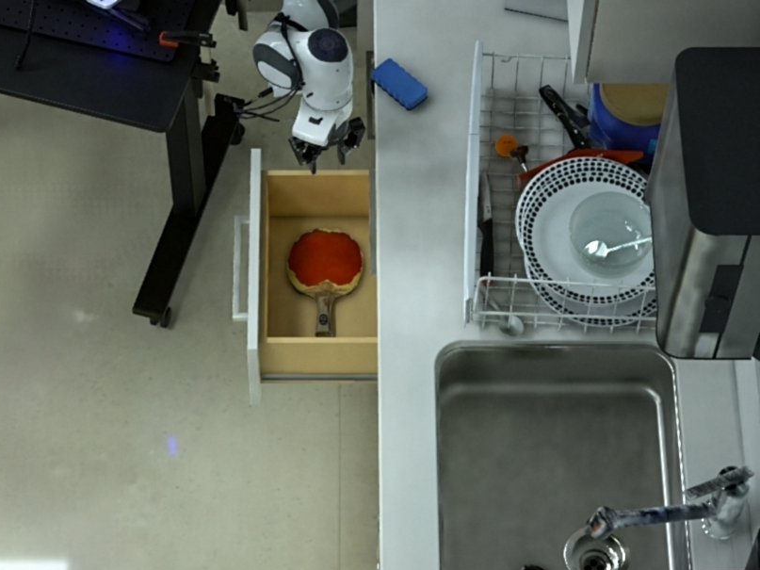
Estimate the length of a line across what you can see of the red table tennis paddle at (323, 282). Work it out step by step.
Physical size ≈ 13.4 cm
Endpoints: (291, 282), (358, 282)
Apparent size = 358 − 291 = 67 px
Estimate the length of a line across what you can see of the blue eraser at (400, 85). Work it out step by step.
Physical size ≈ 11.0 cm
Endpoints: (377, 66), (421, 102)
Apparent size = √((421 − 377)² + (102 − 66)²) = 57 px
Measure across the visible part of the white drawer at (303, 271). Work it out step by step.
Physical size ≈ 42.6 cm
Endpoints: (303, 170), (305, 383)
Apparent size = √((305 − 303)² + (383 − 170)²) = 213 px
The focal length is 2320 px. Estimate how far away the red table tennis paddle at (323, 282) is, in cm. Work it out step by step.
Distance from the camera = focal length × physical size ÷ apparent size = 2320 × 13.4 ÷ 67 = 464.0 cm
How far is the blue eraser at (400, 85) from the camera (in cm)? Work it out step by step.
Distance from the camera = focal length × physical size ÷ apparent size = 2320 × 11.0 ÷ 57 = 447.7 cm
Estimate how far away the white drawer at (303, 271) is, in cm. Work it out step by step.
Distance from the camera = focal length × physical size ÷ apparent size = 2320 × 42.6 ÷ 213 = 464.0 cm
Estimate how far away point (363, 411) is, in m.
5.013
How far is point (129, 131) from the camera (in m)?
5.392
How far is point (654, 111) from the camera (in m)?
4.143
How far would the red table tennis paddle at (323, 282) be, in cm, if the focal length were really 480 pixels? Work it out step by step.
Distance from the camera = focal length × physical size ÷ apparent size = 480 × 13.4 ÷ 67 = 96.0 cm
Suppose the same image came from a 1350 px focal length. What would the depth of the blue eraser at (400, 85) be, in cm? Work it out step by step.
Distance from the camera = focal length × physical size ÷ apparent size = 1350 × 11.0 ÷ 57 = 260.5 cm
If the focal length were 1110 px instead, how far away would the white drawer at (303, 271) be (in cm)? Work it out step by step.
Distance from the camera = focal length × physical size ÷ apparent size = 1110 × 42.6 ÷ 213 = 222.0 cm
